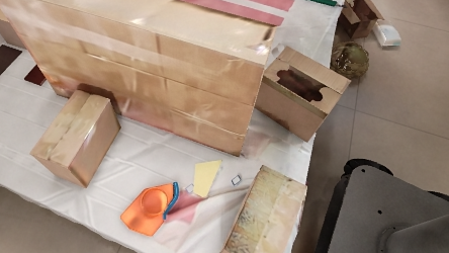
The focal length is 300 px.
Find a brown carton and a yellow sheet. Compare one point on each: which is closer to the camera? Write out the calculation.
Brown carton: pixel (262, 226), depth ≈ 64.3 cm
Yellow sheet: pixel (201, 184), depth ≈ 84.4 cm
Compare the depths: 64.3 < 84.4
Answer: brown carton
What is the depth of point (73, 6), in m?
0.63
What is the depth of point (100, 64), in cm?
76.2
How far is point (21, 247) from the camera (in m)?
1.21
